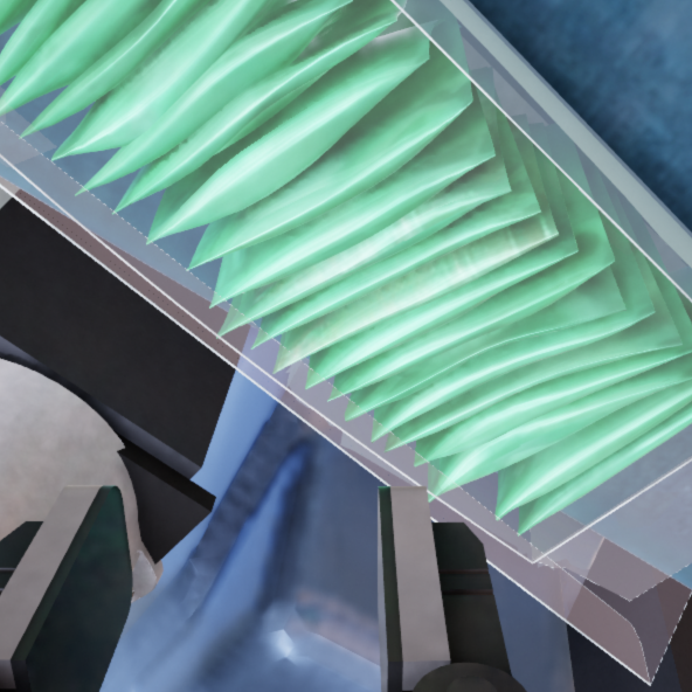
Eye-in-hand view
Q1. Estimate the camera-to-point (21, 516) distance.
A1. 36.2 centimeters

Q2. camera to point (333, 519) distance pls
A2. 50.7 centimeters

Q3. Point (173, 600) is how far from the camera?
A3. 55.9 centimeters

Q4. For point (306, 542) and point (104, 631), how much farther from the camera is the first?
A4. 36.3 centimeters

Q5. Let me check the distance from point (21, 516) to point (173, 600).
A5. 21.7 centimeters

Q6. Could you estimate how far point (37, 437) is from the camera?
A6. 38.4 centimeters

